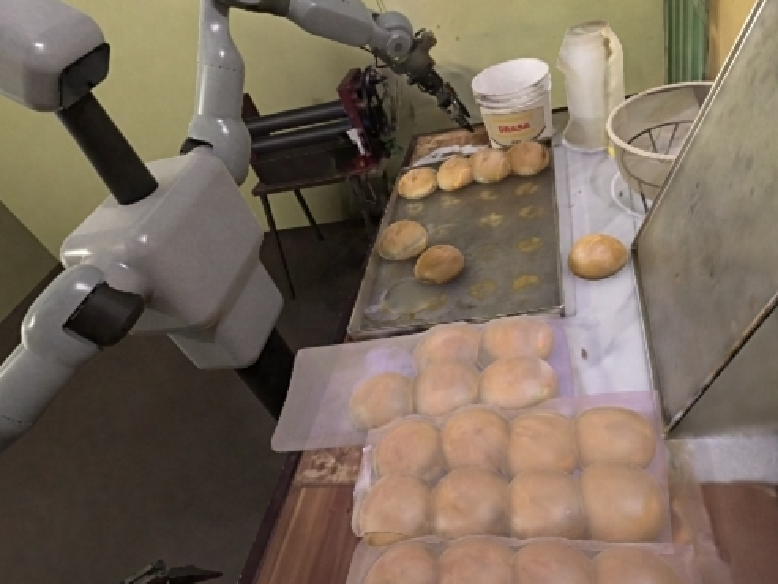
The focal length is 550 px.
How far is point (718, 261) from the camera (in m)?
0.783
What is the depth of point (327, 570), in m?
0.823
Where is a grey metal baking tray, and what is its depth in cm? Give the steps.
Location: (501, 251)
Endpoints: (372, 249), (559, 226)
Size in the image = sqrt((559 - 372)^2 + (249 - 226)^2) = 188 px
True size: about 45.8 cm
Distance from the camera = focal length * true size / size in the image = 550 * 45.8 / 188 = 134.0 cm
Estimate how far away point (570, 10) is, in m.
2.453
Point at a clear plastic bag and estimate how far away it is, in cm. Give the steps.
Location: (360, 374)
Endpoints: (284, 405), (569, 353)
Size in the image = sqrt((569 - 284)^2 + (405 - 353)^2) = 290 px
True size: about 54.8 cm
Distance from the camera = focal length * true size / size in the image = 550 * 54.8 / 290 = 103.9 cm
